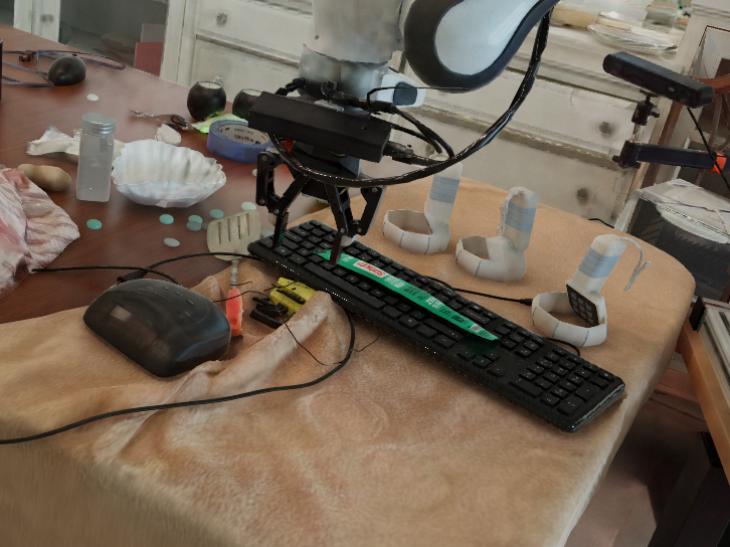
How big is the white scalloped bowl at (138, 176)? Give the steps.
Physical size ≈ 15.1 cm
Edges: (112, 165), (223, 185)
Size in pixels = √((223 - 112)² + (185 - 165)²) = 113 px
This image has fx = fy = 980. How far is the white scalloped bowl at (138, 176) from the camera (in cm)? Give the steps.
Distance = focal length × physical size / size in pixels = 980 × 15.1 / 113 = 131.0 cm
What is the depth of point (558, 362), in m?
1.08
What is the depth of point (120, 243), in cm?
121.1
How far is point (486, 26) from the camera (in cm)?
83.6
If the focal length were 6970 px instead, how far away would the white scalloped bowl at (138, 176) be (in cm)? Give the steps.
Distance = focal length × physical size / size in pixels = 6970 × 15.1 / 113 = 931.4 cm
